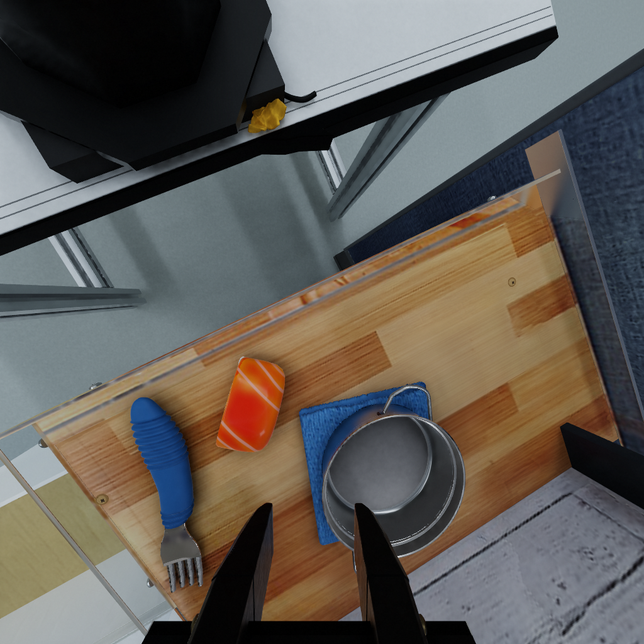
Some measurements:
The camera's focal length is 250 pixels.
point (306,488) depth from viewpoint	19 cm
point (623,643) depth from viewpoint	15 cm
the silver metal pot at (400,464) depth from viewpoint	20 cm
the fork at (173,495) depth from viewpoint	16 cm
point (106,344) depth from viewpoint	65 cm
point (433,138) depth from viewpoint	74 cm
